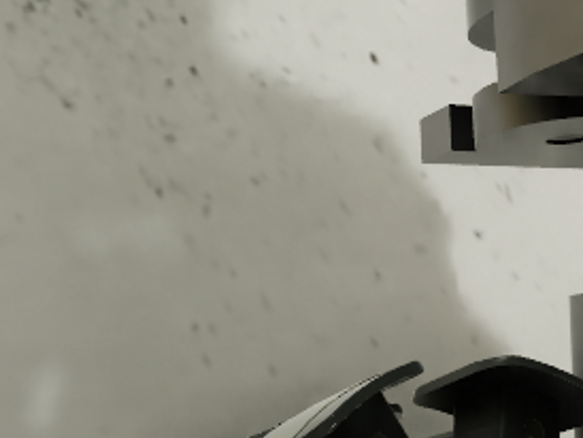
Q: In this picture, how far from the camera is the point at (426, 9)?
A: Approximately 229 mm
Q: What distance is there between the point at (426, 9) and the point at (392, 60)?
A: Approximately 21 mm
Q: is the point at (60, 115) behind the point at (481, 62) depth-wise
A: No
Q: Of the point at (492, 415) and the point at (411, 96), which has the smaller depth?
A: The point at (492, 415)
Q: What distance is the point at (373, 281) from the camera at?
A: Approximately 189 mm
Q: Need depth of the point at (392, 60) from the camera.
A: Approximately 217 mm
